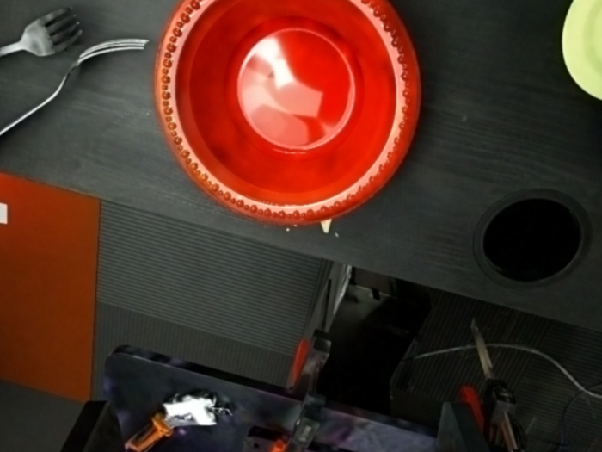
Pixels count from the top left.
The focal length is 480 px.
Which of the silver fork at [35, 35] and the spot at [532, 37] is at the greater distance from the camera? silver fork at [35, 35]
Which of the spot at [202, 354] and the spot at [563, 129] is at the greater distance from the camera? spot at [202, 354]
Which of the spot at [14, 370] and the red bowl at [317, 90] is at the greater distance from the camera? spot at [14, 370]
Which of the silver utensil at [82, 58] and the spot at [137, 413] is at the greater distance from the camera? spot at [137, 413]
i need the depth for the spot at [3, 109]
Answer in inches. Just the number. 16.1
